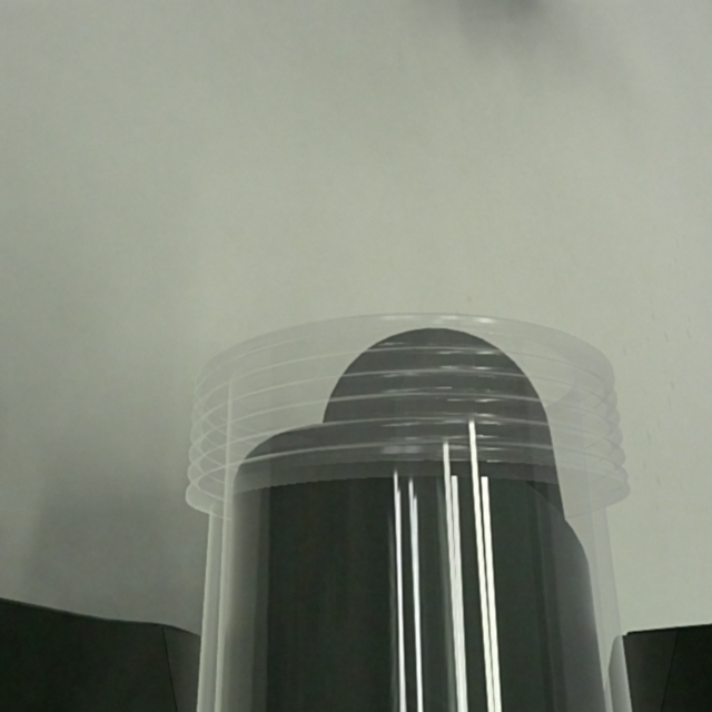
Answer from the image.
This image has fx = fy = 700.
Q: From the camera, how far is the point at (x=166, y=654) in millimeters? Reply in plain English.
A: The range from the camera to the point at (x=166, y=654) is 76 millimetres.
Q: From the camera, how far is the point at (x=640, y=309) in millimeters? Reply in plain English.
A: The range from the camera to the point at (x=640, y=309) is 337 millimetres.
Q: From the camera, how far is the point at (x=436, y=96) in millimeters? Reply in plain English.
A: The range from the camera to the point at (x=436, y=96) is 266 millimetres.
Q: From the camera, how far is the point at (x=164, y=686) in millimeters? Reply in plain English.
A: The range from the camera to the point at (x=164, y=686) is 75 millimetres.
